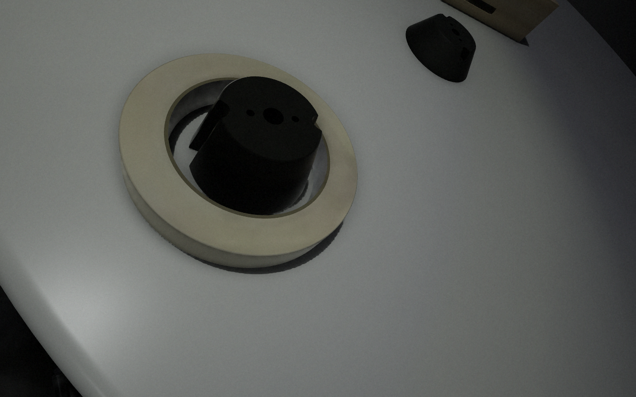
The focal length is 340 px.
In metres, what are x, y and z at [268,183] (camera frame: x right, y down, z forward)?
(-0.022, -0.006, 0.147)

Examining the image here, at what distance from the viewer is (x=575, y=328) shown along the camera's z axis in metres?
0.228

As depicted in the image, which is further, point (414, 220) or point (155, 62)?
point (414, 220)

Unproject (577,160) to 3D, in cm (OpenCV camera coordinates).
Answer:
(26.9, -3.9, 34.8)

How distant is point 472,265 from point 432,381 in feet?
0.262

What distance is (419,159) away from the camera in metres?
0.238

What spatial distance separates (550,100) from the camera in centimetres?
39.1

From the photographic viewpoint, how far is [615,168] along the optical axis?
1.251ft

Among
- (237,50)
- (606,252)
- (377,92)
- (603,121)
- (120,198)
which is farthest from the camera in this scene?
(603,121)

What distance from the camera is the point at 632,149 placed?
1.426ft

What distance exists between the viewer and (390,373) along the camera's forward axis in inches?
6.18

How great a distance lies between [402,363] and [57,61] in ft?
0.711

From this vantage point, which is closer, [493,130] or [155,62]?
[155,62]

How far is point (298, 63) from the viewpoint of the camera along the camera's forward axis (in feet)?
0.752

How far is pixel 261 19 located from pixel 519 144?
0.823ft

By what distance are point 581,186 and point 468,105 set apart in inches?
5.59

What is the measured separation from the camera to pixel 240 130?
13.6 cm
